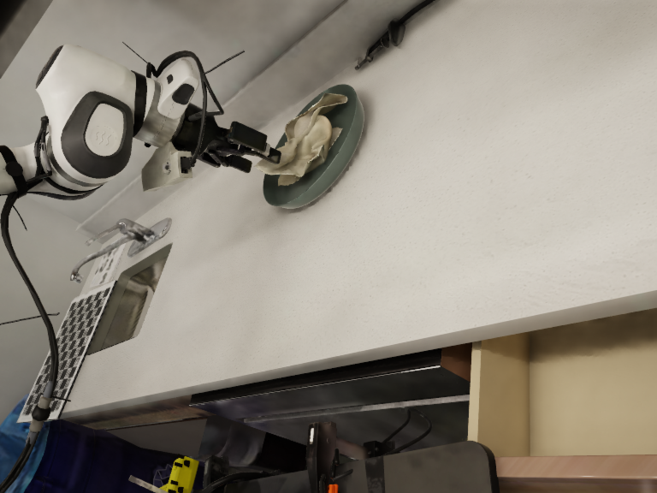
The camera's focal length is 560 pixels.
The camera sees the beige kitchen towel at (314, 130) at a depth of 94.6 cm.
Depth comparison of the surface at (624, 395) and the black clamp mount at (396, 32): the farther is the black clamp mount at (396, 32).
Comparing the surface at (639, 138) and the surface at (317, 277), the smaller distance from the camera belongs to the surface at (639, 138).
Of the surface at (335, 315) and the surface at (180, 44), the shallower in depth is the surface at (335, 315).
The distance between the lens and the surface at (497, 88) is 71.2 cm.
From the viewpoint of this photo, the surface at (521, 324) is 53.5 cm away.
